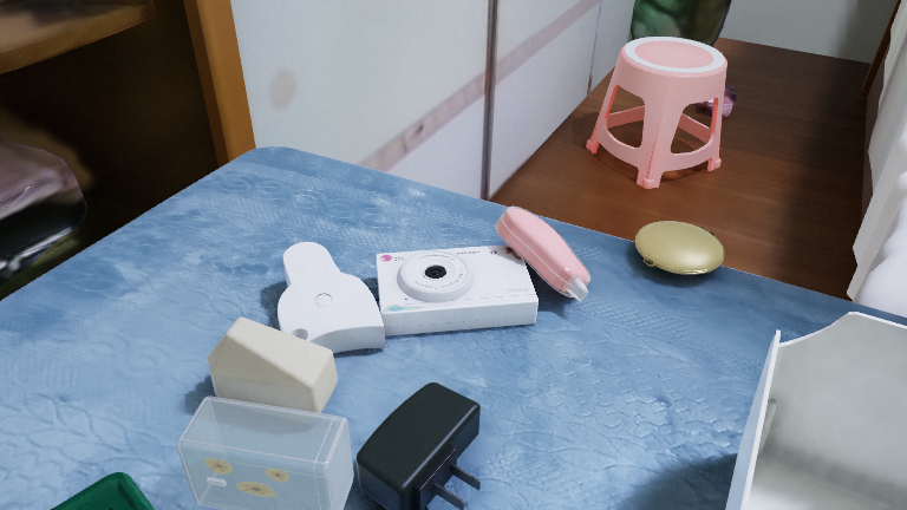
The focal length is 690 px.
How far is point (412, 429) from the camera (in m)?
0.315
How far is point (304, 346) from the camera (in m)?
0.339
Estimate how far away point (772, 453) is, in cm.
33.1
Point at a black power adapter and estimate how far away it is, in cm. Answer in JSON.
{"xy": [435, 413], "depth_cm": 32.2}
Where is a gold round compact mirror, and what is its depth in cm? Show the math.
Position in the image: (658, 237)
Opposite edges: (635, 241), (723, 254)
Size in the image = sqrt((723 - 635)^2 + (254 - 241)^2) = 89 px
Real size ≈ 5.6 cm
Distance from the camera = focal length * real size / size in the image = 690 * 5.6 / 89 = 43.4 cm
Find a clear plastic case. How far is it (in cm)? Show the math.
Position in the image: (284, 445)
Opposite edges: (178, 453), (351, 453)
Size in the image = 351 - 178 = 173 px
Real size ≈ 7.1 cm
Distance from the camera = focal length * real size / size in the image = 690 * 7.1 / 173 = 28.3 cm
